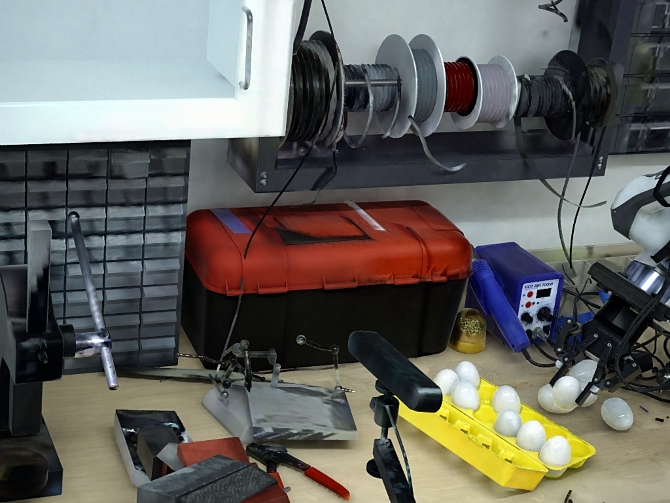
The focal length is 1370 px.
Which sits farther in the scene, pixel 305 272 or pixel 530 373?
pixel 530 373

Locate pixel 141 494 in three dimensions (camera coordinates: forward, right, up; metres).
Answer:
(1.649, -0.233, -0.292)

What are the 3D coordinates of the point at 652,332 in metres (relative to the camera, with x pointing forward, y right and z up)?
(2.558, 0.591, -0.151)

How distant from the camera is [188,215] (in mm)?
2327

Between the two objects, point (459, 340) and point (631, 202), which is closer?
point (631, 202)

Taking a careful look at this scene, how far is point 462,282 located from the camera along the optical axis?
7.665 ft

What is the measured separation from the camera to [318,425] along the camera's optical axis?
6.735 ft

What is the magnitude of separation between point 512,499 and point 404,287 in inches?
17.70

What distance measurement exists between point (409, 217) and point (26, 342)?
33.87 inches

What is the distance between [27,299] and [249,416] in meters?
0.480

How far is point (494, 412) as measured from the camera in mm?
2164

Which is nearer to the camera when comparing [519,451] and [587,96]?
[519,451]

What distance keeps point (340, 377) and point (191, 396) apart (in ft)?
0.853

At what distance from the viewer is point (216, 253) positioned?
7.152ft

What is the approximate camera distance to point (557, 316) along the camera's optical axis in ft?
8.037

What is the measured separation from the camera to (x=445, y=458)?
2.076 m

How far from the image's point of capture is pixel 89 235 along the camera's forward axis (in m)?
2.108
